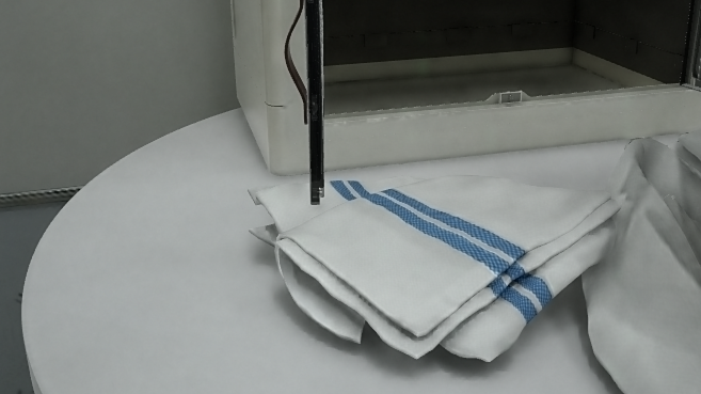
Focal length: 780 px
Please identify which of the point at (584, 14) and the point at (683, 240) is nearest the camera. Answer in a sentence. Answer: Depth-wise, of the point at (584, 14) and the point at (683, 240), the nearer is the point at (683, 240).
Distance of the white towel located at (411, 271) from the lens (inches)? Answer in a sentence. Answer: In camera coordinates, the white towel located at (411, 271) has a depth of 17.3 in.
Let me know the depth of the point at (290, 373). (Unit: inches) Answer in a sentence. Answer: Along the camera's viewing axis, the point at (290, 373) is 16.8 in out.
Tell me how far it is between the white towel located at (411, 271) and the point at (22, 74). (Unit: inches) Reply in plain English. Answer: Straight-line distance, the white towel located at (411, 271) to the point at (22, 74): 29.5 in.
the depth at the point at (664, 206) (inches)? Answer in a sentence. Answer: From where the picture was taken, the point at (664, 206) is about 17.6 in away.
